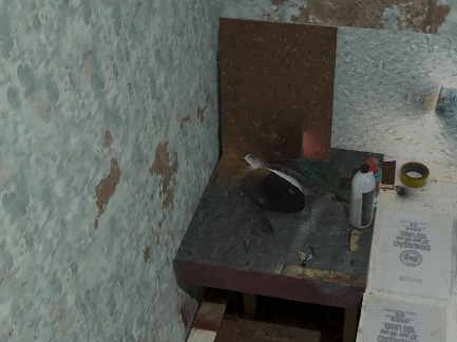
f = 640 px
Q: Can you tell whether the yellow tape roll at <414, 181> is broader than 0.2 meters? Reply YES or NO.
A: NO
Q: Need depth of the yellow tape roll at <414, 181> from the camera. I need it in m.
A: 2.6 meters
